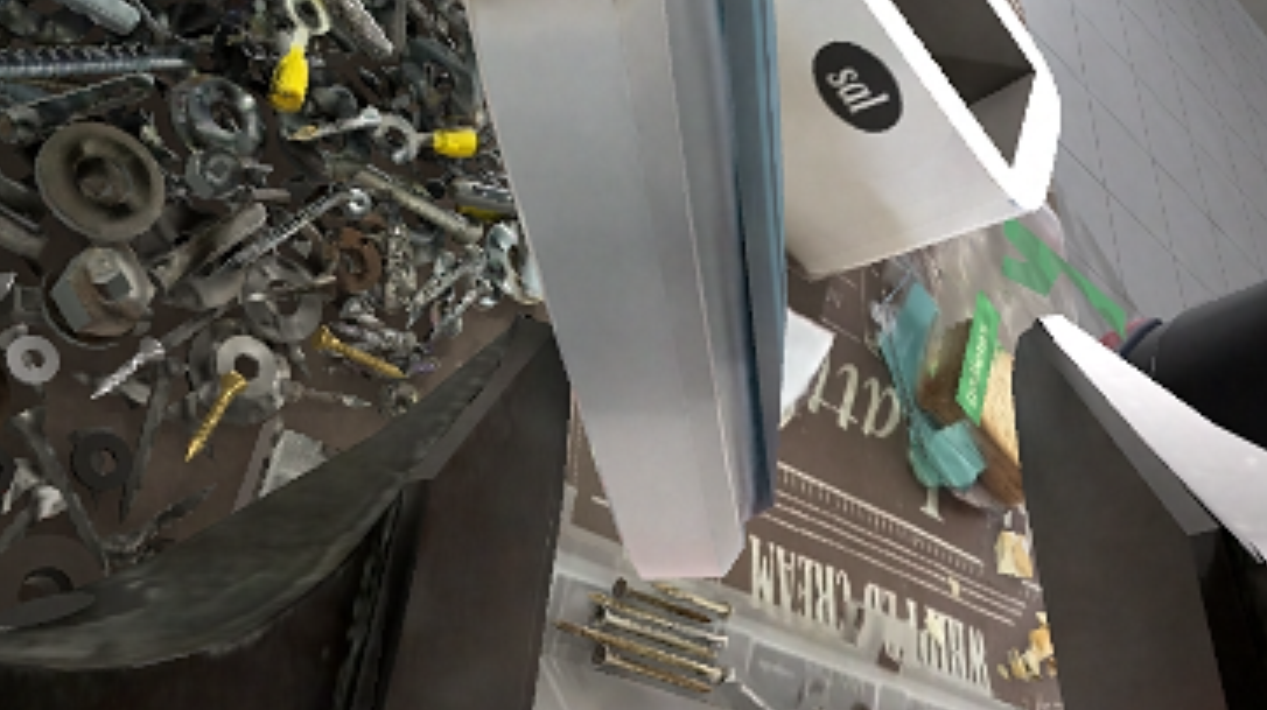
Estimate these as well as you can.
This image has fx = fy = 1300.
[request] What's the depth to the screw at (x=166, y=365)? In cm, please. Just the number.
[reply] 27.7
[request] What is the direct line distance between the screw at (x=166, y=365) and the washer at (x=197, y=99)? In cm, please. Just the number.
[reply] 6.2
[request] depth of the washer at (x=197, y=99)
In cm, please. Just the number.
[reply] 29.7
